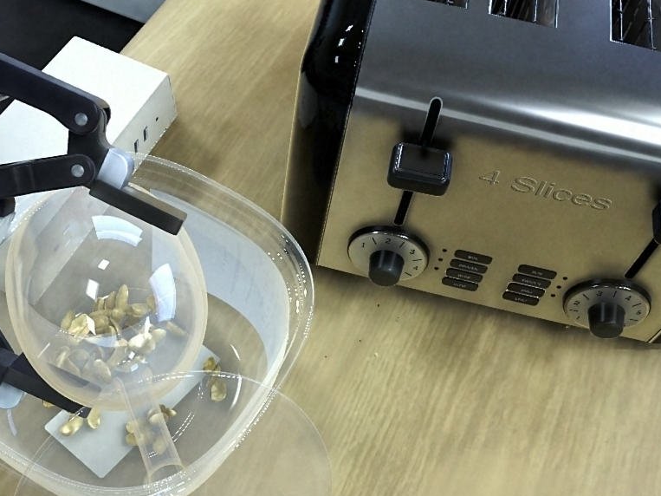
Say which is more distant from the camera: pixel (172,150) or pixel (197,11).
pixel (197,11)
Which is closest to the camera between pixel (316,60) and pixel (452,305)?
pixel (316,60)
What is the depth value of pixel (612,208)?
0.449 metres
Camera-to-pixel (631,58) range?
0.438 metres
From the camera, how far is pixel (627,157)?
0.423 metres
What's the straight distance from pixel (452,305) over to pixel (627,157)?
0.175 metres
